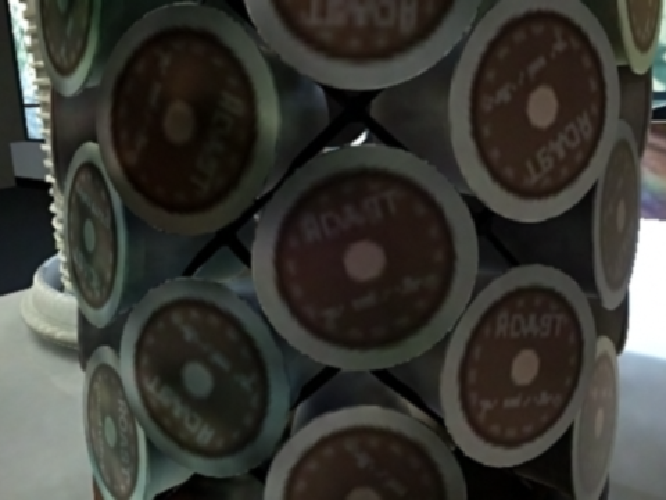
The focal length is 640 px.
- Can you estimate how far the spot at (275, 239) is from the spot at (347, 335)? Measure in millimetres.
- It comes to 27 mm.
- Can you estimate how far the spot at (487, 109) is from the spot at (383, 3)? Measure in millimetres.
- It comes to 31 mm.
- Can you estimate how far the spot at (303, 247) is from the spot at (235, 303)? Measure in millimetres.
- It comes to 22 mm.
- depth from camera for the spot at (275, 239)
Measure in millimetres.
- Estimated at 142 mm.
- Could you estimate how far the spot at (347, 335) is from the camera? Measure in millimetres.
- I'd estimate 146 mm.
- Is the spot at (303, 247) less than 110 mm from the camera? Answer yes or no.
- No.
